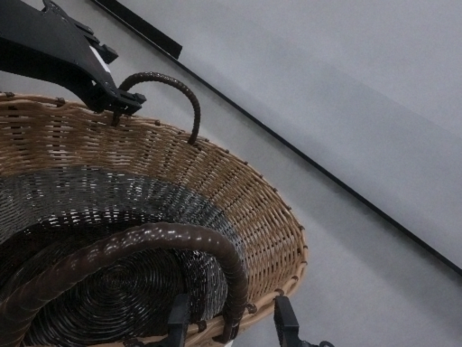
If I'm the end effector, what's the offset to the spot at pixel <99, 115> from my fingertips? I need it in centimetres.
19.2 cm left, 12.9 cm up, 18.9 cm forward
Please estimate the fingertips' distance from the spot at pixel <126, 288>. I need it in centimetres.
33.9 cm
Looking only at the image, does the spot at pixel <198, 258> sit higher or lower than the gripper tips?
higher
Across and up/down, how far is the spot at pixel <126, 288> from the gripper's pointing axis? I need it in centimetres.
20.0 cm left, 18.6 cm down
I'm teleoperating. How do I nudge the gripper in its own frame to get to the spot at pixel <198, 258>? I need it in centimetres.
8.0 cm left, 19.4 cm down, 29.4 cm forward
